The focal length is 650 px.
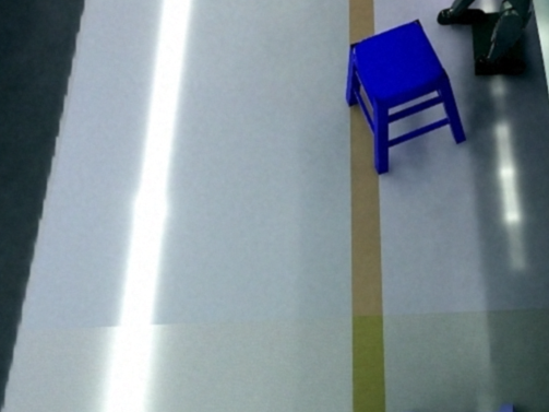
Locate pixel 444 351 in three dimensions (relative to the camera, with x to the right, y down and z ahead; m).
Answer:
(0.583, 0.497, 2.231)

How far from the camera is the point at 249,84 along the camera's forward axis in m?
2.777

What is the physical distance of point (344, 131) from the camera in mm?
2601

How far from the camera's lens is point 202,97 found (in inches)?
110.45

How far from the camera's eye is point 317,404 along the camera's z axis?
227.7 cm

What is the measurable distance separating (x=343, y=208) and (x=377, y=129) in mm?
378

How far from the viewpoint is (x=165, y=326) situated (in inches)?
98.37

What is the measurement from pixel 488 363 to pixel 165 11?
2042mm

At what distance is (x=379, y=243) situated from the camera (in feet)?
7.916

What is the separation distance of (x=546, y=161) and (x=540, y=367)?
0.758 m

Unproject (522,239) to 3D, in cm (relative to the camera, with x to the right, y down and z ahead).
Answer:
(89.6, 12.6, 229.0)

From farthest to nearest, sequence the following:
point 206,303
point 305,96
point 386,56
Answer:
point 305,96
point 206,303
point 386,56

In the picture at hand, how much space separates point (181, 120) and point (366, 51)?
3.061 feet

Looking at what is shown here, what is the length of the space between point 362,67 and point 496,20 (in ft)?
2.688

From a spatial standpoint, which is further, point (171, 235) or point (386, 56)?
point (171, 235)

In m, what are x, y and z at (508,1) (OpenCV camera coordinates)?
(0.822, -0.722, 2.174)

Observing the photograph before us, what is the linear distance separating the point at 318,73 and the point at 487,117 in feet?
2.395

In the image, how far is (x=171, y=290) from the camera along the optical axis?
2.540m

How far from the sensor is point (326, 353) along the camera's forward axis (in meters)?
2.326

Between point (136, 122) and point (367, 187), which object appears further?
point (136, 122)

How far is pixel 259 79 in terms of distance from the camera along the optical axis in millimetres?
2776

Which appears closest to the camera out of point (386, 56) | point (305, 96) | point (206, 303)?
point (386, 56)

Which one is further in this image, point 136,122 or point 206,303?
point 136,122
